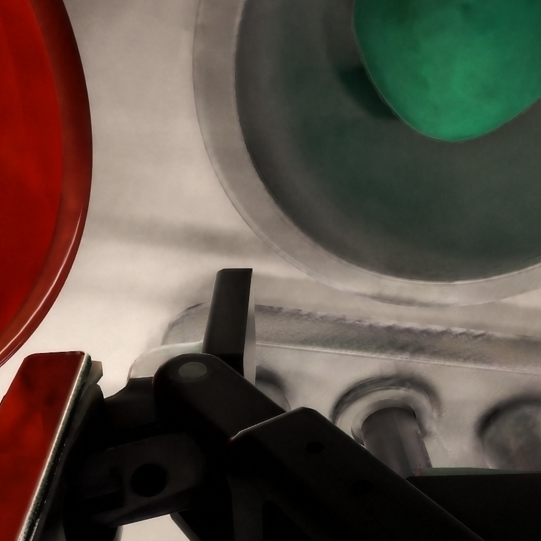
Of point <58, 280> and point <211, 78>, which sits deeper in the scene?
Point <211, 78>
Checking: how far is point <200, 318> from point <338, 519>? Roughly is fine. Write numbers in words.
Eighteen centimetres
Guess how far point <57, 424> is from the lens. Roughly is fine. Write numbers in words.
Ten centimetres
